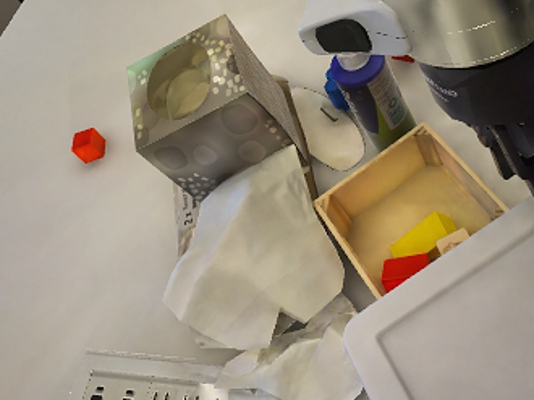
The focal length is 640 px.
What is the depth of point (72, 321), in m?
0.70
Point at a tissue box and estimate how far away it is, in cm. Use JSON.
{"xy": [194, 109], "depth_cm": 55.0}
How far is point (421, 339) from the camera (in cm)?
43.3
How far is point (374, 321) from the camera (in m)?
0.45
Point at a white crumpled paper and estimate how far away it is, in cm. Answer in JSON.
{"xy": [298, 274], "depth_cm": 56.5}
